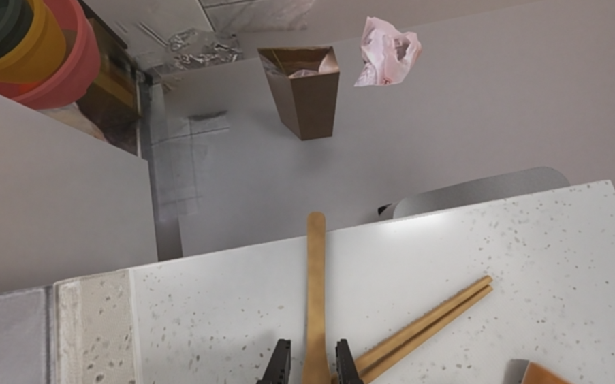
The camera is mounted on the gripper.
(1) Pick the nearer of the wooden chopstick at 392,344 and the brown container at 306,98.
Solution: the wooden chopstick
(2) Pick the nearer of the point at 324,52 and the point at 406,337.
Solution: the point at 406,337
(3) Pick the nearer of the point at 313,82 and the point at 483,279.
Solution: the point at 483,279
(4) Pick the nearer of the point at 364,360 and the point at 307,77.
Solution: the point at 364,360
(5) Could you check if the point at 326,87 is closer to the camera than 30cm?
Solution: no
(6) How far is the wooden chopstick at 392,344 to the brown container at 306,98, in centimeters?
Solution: 76.3cm
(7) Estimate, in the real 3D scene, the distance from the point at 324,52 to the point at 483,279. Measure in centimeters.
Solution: 72.4cm
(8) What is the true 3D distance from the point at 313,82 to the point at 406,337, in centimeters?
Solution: 71.2cm
